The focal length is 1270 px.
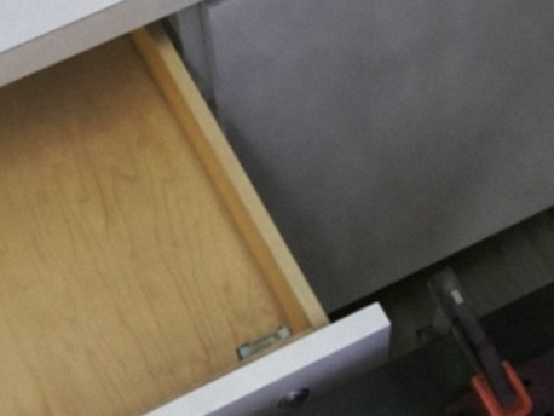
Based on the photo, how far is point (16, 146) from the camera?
1060 millimetres

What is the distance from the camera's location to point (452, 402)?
0.846 m

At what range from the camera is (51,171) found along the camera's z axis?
3.436 feet

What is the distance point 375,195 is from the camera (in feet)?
4.635

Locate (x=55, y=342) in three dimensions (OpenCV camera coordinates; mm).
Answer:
(-170, 103, 976)

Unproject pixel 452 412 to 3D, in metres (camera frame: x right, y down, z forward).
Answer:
(0.115, 0.133, 0.843)

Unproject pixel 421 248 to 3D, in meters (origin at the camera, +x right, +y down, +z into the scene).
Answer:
(0.181, 0.050, 1.606)

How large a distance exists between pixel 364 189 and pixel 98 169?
0.418 m

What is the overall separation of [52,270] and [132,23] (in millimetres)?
207

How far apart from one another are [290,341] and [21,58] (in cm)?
28.7

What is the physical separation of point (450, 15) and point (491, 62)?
0.431 feet

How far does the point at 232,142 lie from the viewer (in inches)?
46.12

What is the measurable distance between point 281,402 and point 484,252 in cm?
94.8

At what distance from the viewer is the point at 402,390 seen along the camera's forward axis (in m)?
0.863

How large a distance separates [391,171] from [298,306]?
502 mm

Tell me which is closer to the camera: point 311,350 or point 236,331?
point 311,350

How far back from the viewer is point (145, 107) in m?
1.073

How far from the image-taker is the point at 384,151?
4.377 ft

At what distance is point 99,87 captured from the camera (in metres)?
1.084
